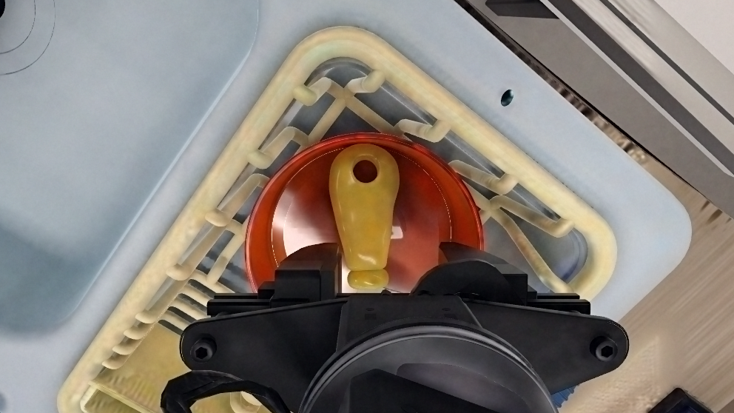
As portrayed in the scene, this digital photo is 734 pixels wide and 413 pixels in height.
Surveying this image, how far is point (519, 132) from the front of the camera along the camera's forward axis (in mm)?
172

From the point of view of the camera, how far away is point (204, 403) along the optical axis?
21.8 centimetres

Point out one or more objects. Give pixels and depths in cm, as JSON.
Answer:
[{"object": "pale yellow dish rack", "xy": [89, 395], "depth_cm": 19.7}, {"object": "yellow-handled knife", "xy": [357, 229], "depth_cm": 20.0}]

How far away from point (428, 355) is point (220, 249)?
0.187 meters

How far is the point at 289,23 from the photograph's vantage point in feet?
0.521

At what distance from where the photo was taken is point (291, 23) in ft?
0.521

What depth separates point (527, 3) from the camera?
2.344 feet

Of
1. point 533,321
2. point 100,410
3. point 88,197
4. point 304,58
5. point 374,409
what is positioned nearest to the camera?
point 374,409

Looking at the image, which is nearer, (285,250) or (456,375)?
(456,375)

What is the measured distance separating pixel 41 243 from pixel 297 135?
133mm

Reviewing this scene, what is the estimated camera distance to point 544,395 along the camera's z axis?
0.243 feet

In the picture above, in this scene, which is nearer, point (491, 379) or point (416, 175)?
point (491, 379)

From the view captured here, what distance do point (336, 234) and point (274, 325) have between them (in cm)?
10.3

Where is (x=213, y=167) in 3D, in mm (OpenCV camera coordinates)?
(-49, -12, 167)

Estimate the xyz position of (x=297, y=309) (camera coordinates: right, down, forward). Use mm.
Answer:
(-16, 23, 120)

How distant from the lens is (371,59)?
6.12 inches

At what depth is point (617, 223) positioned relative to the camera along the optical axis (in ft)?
0.605

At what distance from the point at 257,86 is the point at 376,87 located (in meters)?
0.038
